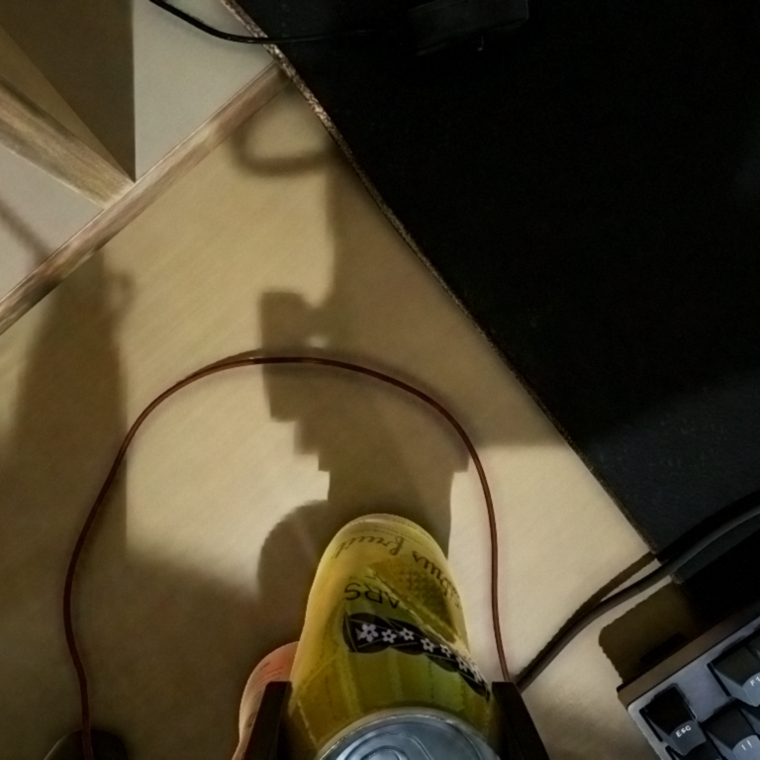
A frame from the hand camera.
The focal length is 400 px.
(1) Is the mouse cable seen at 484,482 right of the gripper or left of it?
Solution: right
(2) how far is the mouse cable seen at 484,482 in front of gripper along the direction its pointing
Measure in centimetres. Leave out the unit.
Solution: 8.3
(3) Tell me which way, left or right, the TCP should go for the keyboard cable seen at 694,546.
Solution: right
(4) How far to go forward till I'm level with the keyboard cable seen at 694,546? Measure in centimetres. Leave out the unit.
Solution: 7.7
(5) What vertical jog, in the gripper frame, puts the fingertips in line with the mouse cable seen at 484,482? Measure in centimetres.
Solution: up: 4.5
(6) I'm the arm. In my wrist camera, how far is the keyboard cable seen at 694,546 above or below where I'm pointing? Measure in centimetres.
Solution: up: 1.3
